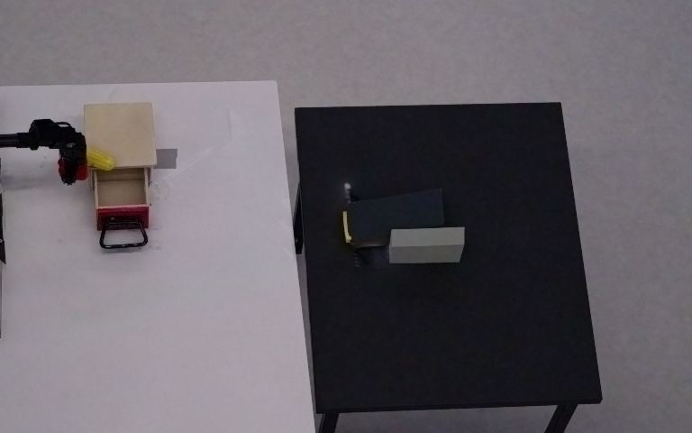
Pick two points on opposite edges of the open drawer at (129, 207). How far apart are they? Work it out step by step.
Real size ≈ 11.3 cm
Edge pixels: (95, 209), (149, 206)
Size in the image = √((149 − 95)² + (209 − 206)²) = 54 px
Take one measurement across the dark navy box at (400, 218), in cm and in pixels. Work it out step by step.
Real size ≈ 22.2 cm
Edge pixels: (344, 228), (443, 211)
Size in the image = √((443 − 344)² + (228 − 211)²) = 100 px
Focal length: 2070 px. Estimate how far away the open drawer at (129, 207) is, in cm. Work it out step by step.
Depth = focal length × real size / size in the image = 2070 × 11.3 / 54 = 433.2 cm
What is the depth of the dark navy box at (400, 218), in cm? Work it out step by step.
Depth = focal length × real size / size in the image = 2070 × 22.2 / 100 = 459.5 cm
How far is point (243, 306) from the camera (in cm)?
440.2
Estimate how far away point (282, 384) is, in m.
4.329
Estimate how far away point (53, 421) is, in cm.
424.5
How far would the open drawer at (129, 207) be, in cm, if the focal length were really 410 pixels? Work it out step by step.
Depth = focal length × real size / size in the image = 410 × 11.3 / 54 = 85.8 cm
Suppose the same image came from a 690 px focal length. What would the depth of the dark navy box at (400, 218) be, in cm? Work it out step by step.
Depth = focal length × real size / size in the image = 690 × 22.2 / 100 = 153.2 cm
